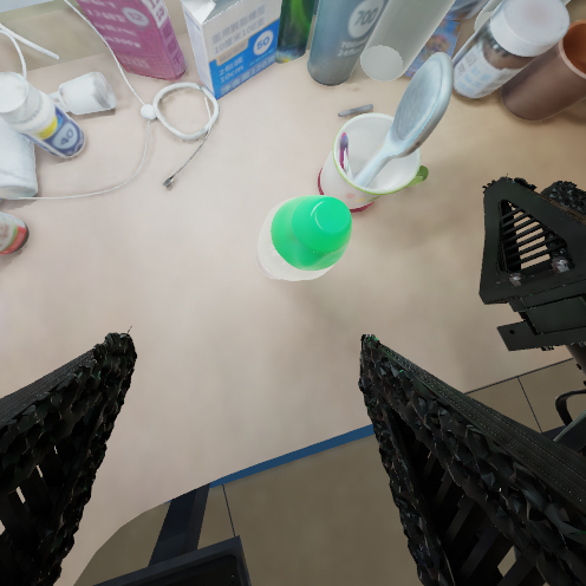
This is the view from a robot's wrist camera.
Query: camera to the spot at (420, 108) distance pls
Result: 22.7 centimeters from the camera.
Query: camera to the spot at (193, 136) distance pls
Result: 31.7 centimeters from the camera.
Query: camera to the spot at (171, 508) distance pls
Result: 47.7 centimeters from the camera.
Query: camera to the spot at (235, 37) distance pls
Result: 24.8 centimeters from the camera.
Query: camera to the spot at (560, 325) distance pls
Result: 16.3 centimeters from the camera.
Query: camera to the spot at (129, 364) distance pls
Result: 9.1 centimeters from the camera.
